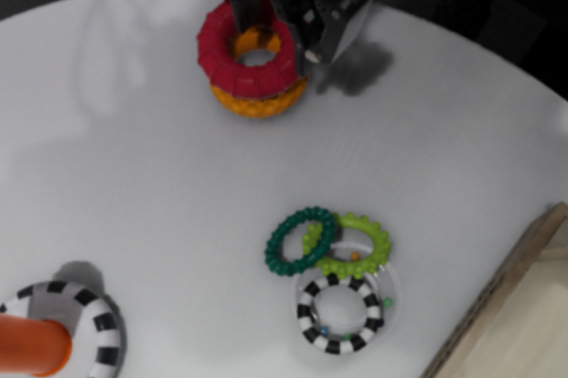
How far is the dark green ring located at 271,246 to the orange post located at 26,360 (centimetres)? Tell me briefly.
Close to 19 cm.
Do you know how wide the striped ring located at 367,329 is (centimetres)? Answer in a sentence.
My estimate is 6 cm.
Quick check: how far is the striped ring located at 367,329 from the light green ring located at 378,238 (centimetres)? Answer in a sentence.
That's roughly 7 cm.
Nearer to camera: the dark green ring located at 271,246, or the orange post located at 26,360? Tell me briefly.
The orange post, by the look of it.
